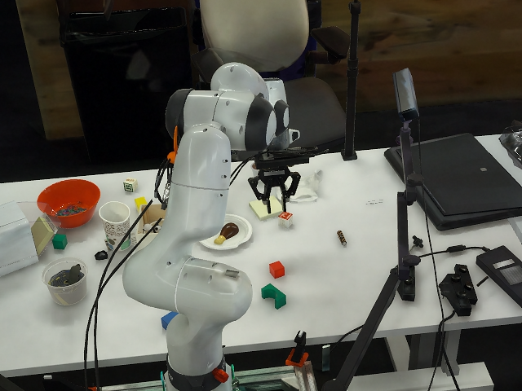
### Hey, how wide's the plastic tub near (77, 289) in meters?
0.11 m

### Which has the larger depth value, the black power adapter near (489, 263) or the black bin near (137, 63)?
the black bin

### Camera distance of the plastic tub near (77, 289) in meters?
2.04 m

